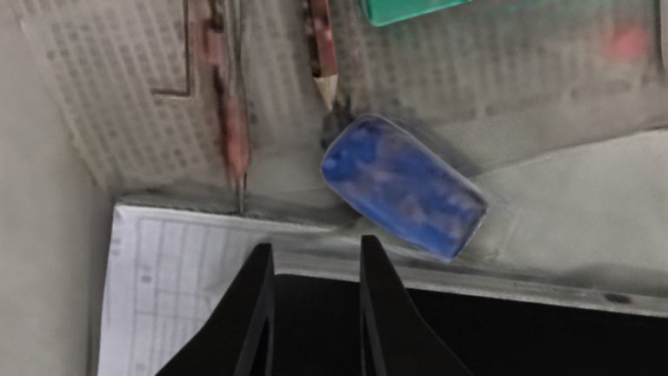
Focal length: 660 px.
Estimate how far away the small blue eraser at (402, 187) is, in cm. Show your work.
Real size ≈ 4.9 cm
Edge pixels: (338, 136), (469, 240)
Size in pixels = √((469 - 338)² + (240 - 136)²) = 167 px
Depth = focal length × real size / size in pixels = 660 × 4.9 / 167 = 19.4 cm
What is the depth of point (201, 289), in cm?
20.8
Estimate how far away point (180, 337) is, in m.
0.216
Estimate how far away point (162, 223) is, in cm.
19.6
